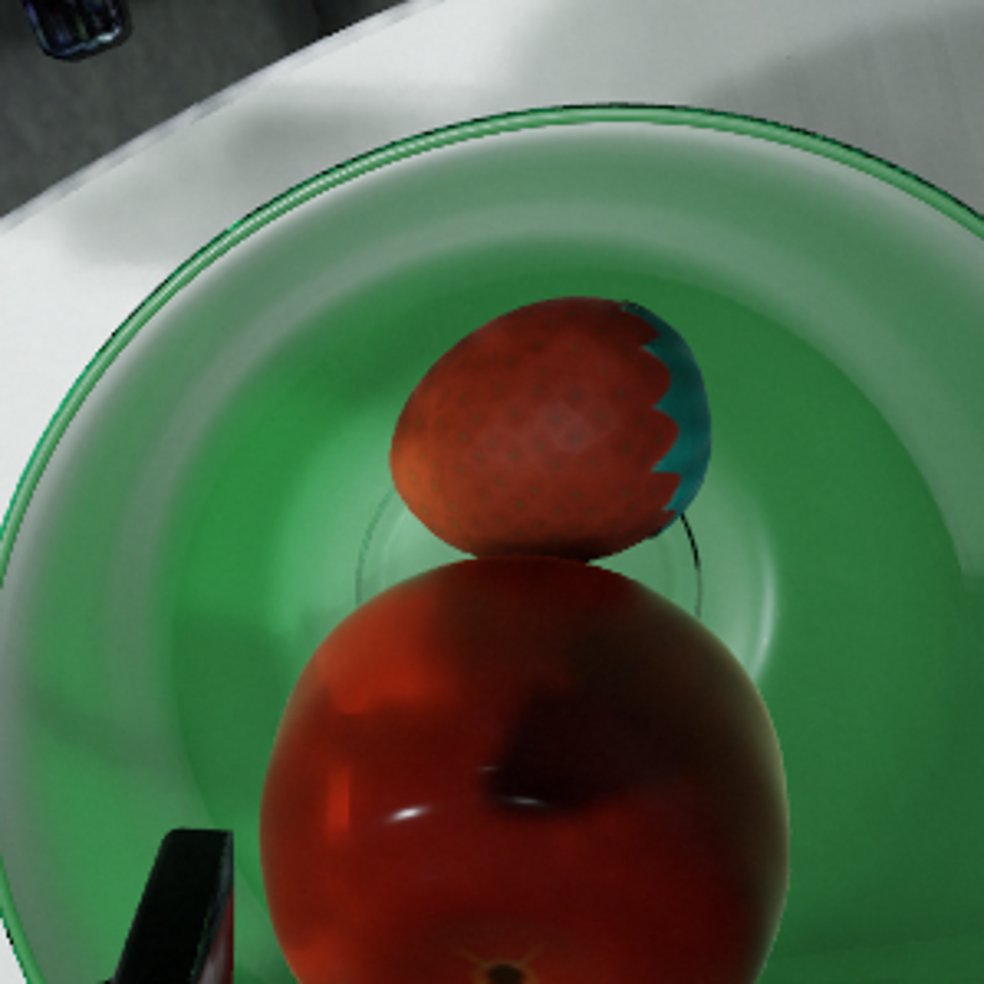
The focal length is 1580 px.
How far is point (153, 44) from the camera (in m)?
0.98
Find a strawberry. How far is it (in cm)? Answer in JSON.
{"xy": [597, 422], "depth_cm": 22.2}
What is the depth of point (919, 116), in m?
0.26
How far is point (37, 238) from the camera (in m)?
0.27
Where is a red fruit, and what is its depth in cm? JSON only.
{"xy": [561, 857], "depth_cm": 19.2}
